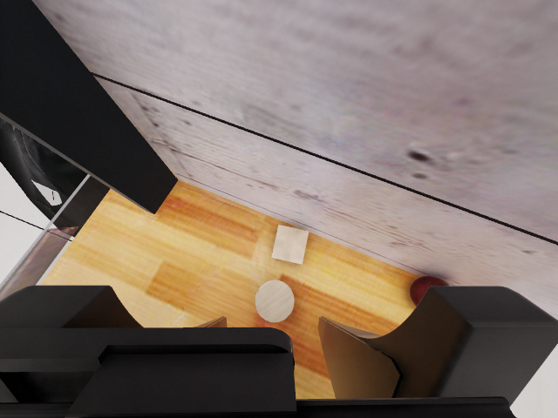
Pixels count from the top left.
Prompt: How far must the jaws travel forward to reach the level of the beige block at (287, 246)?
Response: Ignoring sideways offset, the beige block at (287, 246) is ahead of the fingertips along the tool axis by 6.2 centimetres.

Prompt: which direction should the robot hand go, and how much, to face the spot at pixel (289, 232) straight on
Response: Lining up the fingers on the spot at pixel (289, 232) means moving them 1.5 centimetres to the right and 3.3 centimetres up.

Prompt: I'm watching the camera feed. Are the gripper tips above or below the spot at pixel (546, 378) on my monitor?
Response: The gripper tips appear above the spot at pixel (546, 378) in the picture.

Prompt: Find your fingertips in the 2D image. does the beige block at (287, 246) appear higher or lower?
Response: The beige block at (287, 246) is higher in the 2D image.

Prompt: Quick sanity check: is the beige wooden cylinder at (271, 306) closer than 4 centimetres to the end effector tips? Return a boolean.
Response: true

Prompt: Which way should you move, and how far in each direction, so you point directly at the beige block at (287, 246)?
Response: Relative to where the gripper currently aims, the beige block at (287, 246) lies 1.3 centimetres to the right and 2.1 centimetres up.

